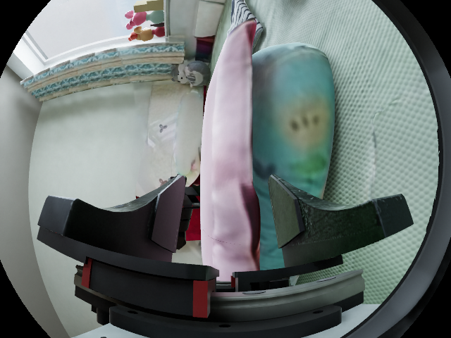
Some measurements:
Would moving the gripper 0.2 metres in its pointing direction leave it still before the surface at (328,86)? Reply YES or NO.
NO.
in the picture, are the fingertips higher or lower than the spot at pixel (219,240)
Higher.
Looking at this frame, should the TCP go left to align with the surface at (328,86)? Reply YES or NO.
NO.
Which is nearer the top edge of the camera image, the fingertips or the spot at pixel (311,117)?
The spot at pixel (311,117).
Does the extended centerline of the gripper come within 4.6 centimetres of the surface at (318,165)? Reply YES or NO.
NO.
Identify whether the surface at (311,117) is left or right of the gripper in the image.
Right.
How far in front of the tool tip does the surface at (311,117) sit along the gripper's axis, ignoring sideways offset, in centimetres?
Approximately 6.9 centimetres.
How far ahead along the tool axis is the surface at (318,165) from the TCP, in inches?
Approximately 1.1 inches.
